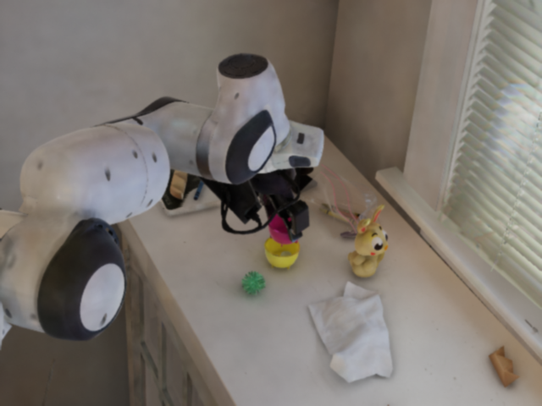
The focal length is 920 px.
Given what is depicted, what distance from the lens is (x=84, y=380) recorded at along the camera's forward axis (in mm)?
1995

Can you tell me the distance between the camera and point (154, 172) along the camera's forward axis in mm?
1016

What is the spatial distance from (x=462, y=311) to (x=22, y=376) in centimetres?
95.2

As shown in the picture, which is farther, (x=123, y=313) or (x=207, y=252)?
(x=123, y=313)

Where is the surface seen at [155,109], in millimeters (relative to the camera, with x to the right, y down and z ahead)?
(-158, -128, 1250)

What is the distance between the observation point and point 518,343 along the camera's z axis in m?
1.420

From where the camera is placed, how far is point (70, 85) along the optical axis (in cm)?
156.5

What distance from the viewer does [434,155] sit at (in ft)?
4.987

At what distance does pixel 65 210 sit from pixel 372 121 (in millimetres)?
888

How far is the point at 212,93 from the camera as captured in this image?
170.7 centimetres

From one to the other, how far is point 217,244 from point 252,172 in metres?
0.361

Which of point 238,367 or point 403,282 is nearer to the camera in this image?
point 238,367

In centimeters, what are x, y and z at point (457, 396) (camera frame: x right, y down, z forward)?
(27.0, 28.0, 132.7)

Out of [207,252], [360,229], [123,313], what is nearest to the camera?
[360,229]

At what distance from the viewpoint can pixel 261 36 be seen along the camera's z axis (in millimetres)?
1683

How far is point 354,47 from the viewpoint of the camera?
67.02 inches

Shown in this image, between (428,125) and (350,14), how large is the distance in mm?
300
